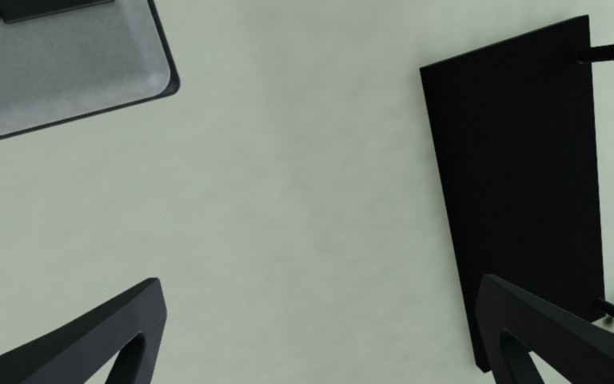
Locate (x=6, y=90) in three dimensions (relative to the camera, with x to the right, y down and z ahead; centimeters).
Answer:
(-42.9, -14.5, 57.1)

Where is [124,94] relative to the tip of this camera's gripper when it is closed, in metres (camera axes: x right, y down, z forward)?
(-0.287, -0.180, 0.506)

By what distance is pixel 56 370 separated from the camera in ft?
0.225

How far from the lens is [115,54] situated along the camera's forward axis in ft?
1.943

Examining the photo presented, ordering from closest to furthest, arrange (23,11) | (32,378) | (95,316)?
(32,378) → (95,316) → (23,11)

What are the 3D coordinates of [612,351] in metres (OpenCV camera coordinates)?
(0.051, 0.027, 0.067)

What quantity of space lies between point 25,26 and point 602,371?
2.330ft

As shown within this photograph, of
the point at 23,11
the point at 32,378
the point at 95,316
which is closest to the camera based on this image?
the point at 32,378

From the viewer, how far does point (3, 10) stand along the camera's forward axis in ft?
1.775

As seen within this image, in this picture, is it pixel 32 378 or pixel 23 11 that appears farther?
pixel 23 11

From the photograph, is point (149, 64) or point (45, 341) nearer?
point (45, 341)

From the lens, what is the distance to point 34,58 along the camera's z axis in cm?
56.9

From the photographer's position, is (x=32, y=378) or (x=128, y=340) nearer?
(x=32, y=378)

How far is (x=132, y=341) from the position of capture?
10.1 cm

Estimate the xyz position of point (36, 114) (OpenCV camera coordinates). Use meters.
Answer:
(-0.403, -0.115, 0.595)

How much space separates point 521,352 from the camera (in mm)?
99

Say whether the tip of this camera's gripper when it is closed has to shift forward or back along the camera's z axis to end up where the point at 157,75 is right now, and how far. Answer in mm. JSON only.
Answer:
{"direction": "forward", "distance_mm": 507}

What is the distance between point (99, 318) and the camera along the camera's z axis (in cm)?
8.3

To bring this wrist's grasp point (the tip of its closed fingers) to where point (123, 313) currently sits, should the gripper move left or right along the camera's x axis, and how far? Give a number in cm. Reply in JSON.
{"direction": "left", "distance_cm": 4.5}

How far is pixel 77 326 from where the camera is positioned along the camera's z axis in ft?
0.260

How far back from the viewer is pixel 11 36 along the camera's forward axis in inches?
21.89

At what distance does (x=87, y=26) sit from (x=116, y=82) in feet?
0.273

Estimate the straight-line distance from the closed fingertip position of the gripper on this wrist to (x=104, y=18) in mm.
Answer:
618

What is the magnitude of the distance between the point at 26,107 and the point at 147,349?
62.8 cm

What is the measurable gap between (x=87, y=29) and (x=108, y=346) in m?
0.623

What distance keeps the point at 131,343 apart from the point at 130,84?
23.33 inches

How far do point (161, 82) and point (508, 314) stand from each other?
0.640m
